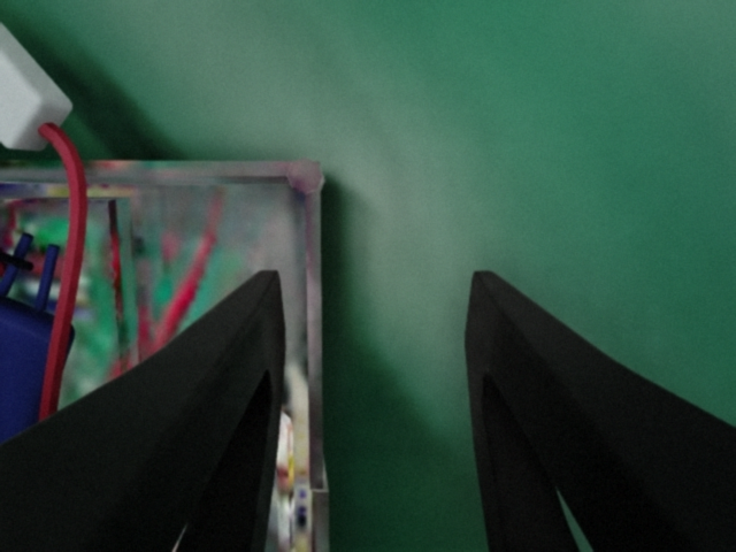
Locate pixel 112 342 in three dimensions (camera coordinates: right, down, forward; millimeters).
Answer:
(-41, 10, 97)

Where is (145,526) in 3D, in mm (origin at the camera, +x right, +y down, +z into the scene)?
(-15, 17, 41)

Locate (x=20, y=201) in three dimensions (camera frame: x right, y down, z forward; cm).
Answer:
(-5.3, -1.1, 9.3)

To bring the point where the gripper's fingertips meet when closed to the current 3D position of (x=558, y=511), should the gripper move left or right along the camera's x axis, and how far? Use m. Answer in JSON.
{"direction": "right", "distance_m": 0.022}

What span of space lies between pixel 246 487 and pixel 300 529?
0.045 metres

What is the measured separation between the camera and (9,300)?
9.2 cm

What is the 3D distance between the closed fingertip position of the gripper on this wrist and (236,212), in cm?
3.0

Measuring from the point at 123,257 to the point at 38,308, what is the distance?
0.048 feet

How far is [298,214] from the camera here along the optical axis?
0.340ft

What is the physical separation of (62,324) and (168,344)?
0.84 inches

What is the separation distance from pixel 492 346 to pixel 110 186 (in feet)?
0.226

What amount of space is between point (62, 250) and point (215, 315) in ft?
0.134

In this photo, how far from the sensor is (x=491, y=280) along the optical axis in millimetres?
82

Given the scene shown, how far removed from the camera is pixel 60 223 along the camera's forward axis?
0.094 metres

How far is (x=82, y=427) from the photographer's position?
0.045 metres

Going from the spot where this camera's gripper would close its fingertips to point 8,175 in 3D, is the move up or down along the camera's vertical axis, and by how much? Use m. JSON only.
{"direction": "up", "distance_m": 0.017}

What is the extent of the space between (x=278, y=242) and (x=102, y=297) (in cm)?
2.9

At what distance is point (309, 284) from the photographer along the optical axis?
85 mm

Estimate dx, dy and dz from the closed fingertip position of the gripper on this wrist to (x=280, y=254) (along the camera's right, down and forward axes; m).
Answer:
(-0.016, -0.008, 0.013)

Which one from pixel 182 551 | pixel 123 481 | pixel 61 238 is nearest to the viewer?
pixel 123 481

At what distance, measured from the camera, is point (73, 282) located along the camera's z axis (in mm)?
74

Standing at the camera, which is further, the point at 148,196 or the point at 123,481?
the point at 148,196

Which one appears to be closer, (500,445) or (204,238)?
(500,445)

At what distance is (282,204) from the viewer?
0.103 metres

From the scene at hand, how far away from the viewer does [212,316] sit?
0.068 meters

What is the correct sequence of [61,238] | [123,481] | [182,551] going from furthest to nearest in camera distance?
1. [61,238]
2. [182,551]
3. [123,481]

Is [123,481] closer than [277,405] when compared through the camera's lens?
Yes
